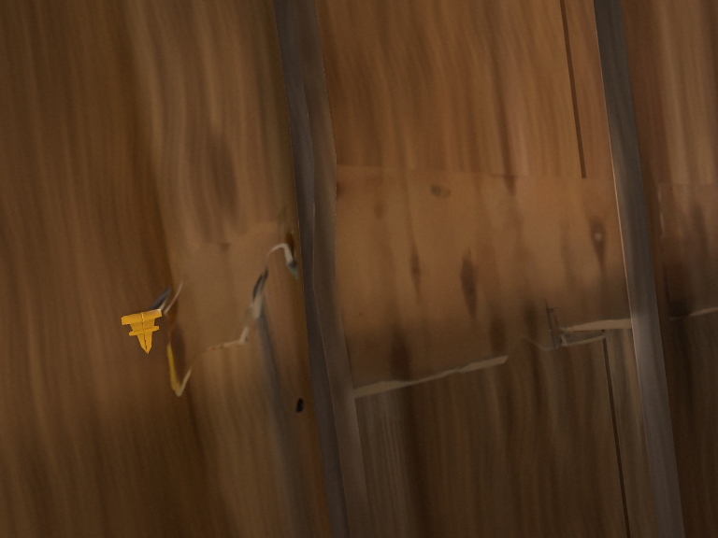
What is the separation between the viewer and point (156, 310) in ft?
14.43

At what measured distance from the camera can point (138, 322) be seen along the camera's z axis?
4.39 m

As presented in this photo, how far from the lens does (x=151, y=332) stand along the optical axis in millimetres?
4402

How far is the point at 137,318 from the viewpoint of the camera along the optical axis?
438.3cm

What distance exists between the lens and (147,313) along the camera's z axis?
14.396ft

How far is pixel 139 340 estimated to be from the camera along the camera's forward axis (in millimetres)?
4397

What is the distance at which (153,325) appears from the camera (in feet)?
14.44

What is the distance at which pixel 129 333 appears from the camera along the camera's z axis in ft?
14.40

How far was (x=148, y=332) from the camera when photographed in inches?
173.21
